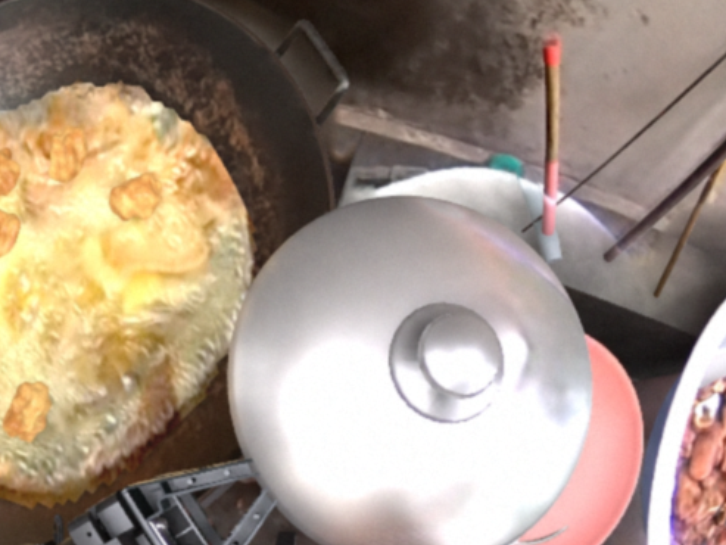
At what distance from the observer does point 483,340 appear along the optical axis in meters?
0.224

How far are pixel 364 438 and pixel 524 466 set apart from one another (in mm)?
85

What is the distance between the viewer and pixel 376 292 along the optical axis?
24.9 cm

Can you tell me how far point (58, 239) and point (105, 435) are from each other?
0.232 m

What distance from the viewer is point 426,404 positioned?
0.226 m

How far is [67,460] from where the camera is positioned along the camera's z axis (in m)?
0.425

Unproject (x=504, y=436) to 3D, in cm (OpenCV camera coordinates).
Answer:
(7.0, 7.9, 23.4)

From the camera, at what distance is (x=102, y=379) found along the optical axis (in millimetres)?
478

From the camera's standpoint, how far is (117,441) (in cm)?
44.0

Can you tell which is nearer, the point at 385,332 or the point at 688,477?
the point at 385,332

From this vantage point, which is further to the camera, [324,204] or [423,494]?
[324,204]

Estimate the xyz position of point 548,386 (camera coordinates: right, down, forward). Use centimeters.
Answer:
(9.8, 5.8, 25.0)

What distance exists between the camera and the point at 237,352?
24.8 centimetres

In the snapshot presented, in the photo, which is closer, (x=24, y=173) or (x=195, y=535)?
(x=195, y=535)

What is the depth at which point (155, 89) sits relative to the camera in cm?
55.3

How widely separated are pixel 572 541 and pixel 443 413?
49.7 cm

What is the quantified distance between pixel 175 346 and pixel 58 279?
0.537 ft
